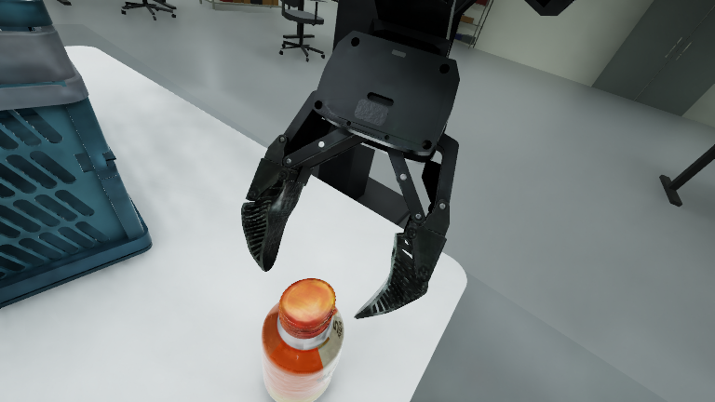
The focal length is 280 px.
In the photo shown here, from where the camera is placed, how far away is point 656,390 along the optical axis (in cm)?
115.3

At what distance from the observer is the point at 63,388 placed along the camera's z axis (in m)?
0.231

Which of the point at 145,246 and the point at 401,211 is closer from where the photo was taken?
the point at 145,246

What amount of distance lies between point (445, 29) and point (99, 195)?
1.143 feet

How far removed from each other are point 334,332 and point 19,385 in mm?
268

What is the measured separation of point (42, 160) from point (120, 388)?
40.1cm

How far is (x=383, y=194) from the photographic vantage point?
4.227 ft

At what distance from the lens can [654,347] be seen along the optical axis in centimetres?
131.2

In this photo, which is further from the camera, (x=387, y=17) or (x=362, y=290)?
(x=362, y=290)

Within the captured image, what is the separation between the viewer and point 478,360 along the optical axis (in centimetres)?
110.2

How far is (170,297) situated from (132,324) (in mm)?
38

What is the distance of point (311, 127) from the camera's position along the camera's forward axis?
0.651 feet

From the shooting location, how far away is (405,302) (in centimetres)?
16.6

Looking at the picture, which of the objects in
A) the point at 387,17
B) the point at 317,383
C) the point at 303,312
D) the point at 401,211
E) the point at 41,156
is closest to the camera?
the point at 387,17

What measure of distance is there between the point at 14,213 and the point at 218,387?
0.350 meters

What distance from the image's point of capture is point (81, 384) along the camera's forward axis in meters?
0.235

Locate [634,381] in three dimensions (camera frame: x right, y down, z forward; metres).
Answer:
(1.171, 0.761, 1.164)

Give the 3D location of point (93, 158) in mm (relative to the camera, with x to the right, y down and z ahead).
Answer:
(-246, -39, 256)

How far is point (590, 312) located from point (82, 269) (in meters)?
1.910

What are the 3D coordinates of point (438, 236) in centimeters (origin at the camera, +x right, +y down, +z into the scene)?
(4.8, 2.1, 16.2)

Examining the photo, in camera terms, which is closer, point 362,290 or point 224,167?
point 362,290

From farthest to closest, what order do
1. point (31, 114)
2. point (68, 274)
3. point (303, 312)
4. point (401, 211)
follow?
point (401, 211)
point (31, 114)
point (68, 274)
point (303, 312)

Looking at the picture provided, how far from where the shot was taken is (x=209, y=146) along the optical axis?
1.782ft
